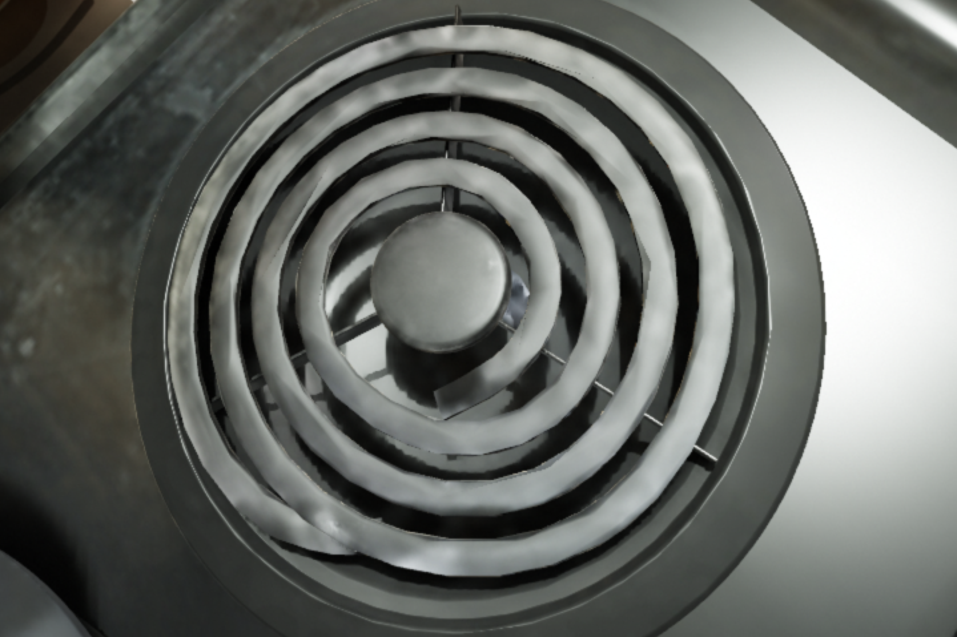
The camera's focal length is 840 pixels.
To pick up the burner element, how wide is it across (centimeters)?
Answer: 14.7
